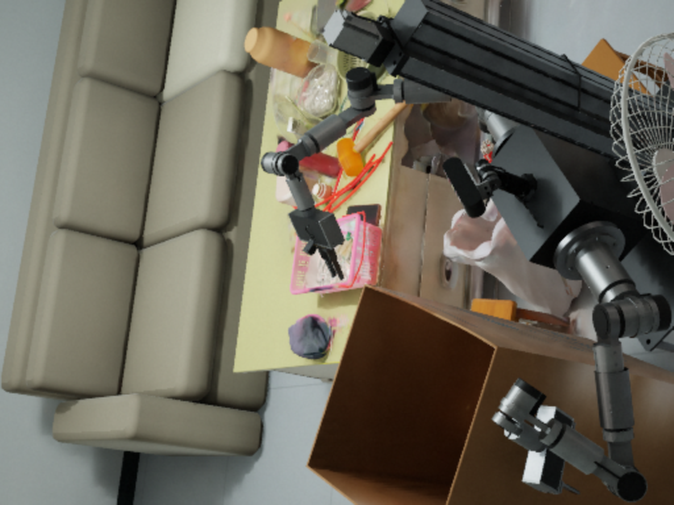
Input: What's the range from the camera to the dark grey pouch at (313,341) in m?
Output: 3.24 meters
Input: I'd like to know which is nearer the camera: the standing fan at (662,154) or the orange mallet at (344,153).
Output: the standing fan
Input: Find the depth of the pink plastic basket at (367,237). Give it in m.
Output: 3.11 meters
